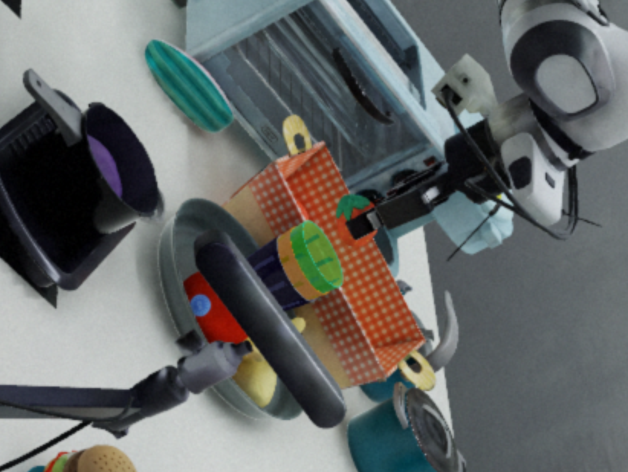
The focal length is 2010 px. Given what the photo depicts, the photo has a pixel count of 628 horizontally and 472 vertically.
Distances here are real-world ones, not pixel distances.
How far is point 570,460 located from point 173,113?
104.6 cm

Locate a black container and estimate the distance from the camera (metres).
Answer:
(57, 164), 1.813 metres

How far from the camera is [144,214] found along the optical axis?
6.027 feet

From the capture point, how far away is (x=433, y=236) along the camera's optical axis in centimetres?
338.3

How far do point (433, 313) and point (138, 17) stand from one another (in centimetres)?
67.1

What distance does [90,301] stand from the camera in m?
1.86

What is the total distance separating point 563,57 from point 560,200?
0.17 m

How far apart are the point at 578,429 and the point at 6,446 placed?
5.069ft

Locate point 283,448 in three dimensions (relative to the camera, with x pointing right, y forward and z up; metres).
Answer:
(-0.032, 2.091, -0.221)

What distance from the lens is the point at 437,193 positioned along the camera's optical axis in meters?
1.99

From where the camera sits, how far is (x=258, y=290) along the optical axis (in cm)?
146.2

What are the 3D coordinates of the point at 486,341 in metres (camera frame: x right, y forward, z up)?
(0.276, 3.220, -0.169)

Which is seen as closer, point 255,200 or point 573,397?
point 255,200

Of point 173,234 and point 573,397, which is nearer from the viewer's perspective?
point 173,234

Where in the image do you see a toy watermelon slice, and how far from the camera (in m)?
(190, 89), 2.218 m

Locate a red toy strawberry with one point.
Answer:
[353, 202]

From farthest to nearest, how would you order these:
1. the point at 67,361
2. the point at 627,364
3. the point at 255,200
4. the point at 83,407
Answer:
the point at 627,364 → the point at 255,200 → the point at 67,361 → the point at 83,407

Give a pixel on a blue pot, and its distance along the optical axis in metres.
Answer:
(398,449), 2.210 metres

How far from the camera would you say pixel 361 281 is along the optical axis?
7.613 ft

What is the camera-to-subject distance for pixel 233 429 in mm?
2004

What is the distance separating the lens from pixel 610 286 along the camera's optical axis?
314.1 cm
